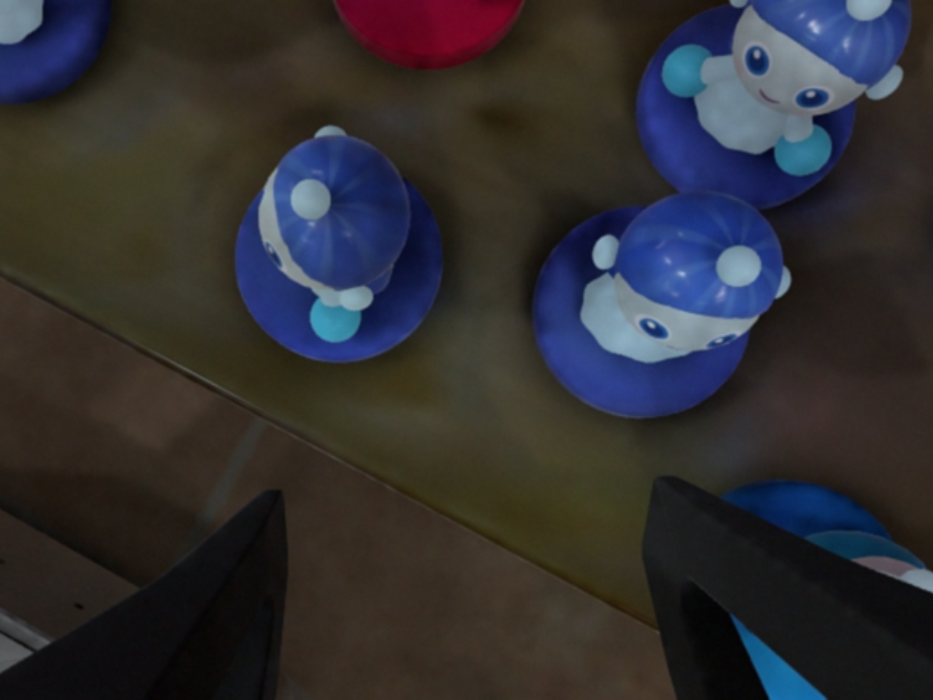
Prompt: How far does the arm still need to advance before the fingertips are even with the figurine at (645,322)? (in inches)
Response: About 1.1 inches along the axis.

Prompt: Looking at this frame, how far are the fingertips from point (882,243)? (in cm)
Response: Estimated at 12.1 centimetres.

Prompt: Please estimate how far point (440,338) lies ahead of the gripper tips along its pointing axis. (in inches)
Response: Approx. 2.5 inches.

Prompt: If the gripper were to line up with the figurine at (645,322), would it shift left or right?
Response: Right, judging by the image.

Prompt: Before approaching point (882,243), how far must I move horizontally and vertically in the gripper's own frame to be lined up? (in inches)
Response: Move the gripper 3.8 inches to the right and 0.7 inches up.

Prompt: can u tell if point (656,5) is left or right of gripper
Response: For point (656,5), it's right.

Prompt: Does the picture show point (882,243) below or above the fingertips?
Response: In the picture, point (882,243) is above the fingertips.

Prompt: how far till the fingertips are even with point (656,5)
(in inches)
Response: 4.1 inches.

